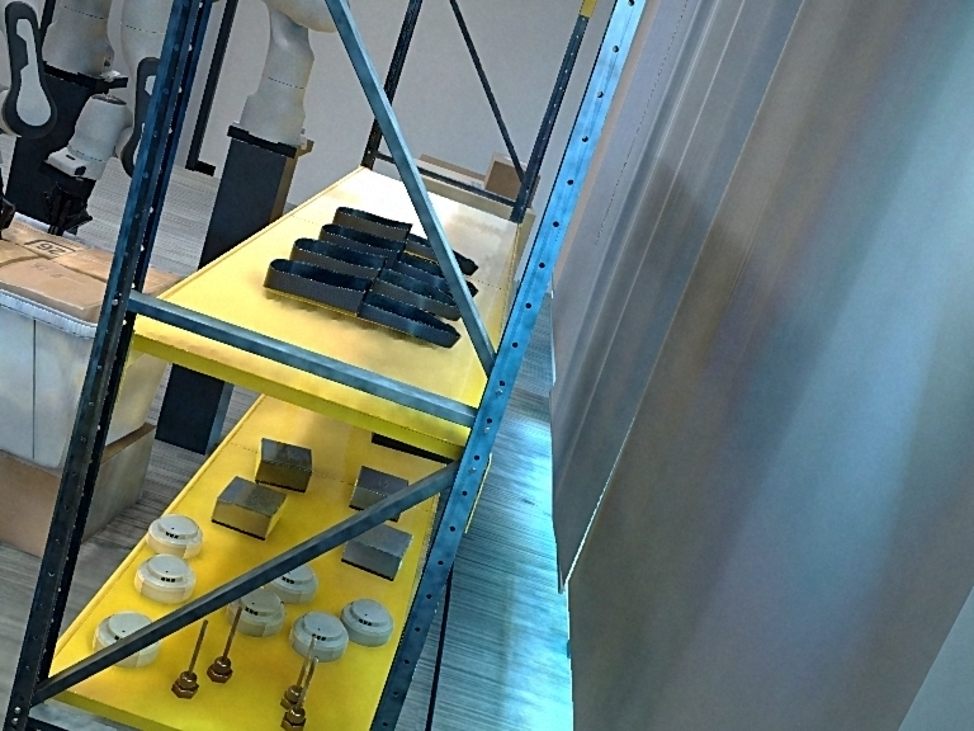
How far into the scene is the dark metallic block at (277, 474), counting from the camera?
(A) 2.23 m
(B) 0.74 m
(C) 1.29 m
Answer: A
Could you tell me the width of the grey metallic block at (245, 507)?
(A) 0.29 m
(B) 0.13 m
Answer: B
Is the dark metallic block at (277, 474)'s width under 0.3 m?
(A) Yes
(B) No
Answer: A
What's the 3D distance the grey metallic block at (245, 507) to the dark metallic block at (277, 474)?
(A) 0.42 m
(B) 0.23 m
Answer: B
